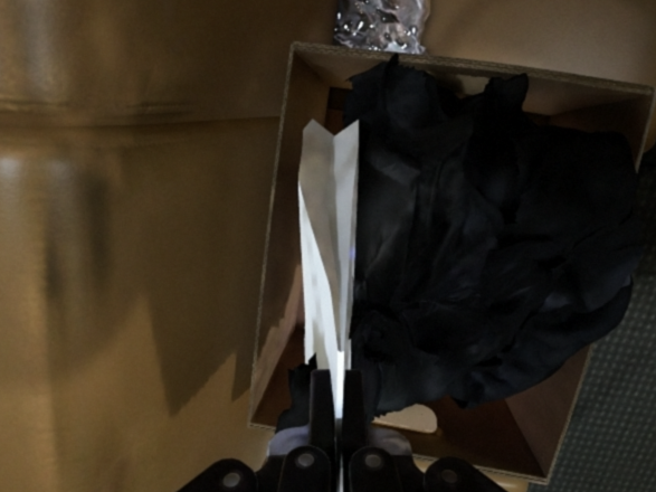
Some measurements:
Question: Depth reading at the spot at (219,486)?
Answer: Roughly 112 mm

Question: What is the distance between the camera and the black cloth located at (547,272)?
Answer: Roughly 359 mm

Question: The spot at (302,469) vs the spot at (29,355): is the first one farther from the camera? Write 1 for yes and 0 for no.
Answer: 0

